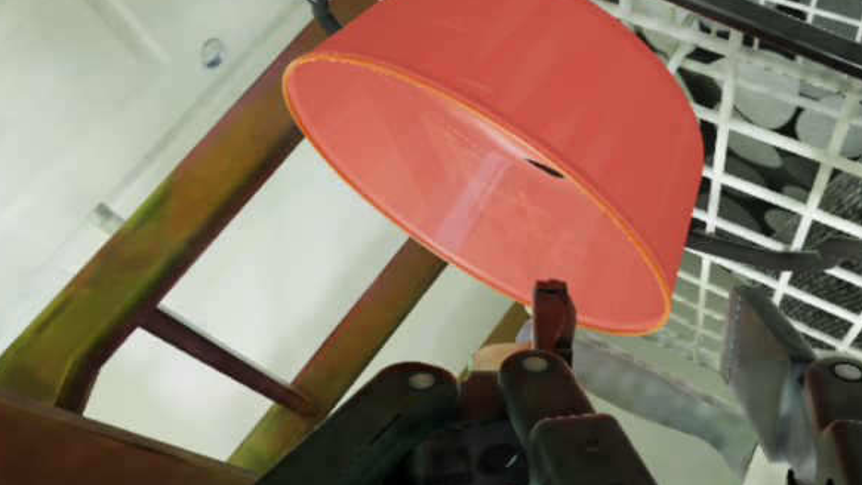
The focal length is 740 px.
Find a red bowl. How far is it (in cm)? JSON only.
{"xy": [455, 63], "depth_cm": 15.2}
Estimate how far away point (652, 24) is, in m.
0.170
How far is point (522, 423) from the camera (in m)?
0.109
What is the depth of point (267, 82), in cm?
61.1
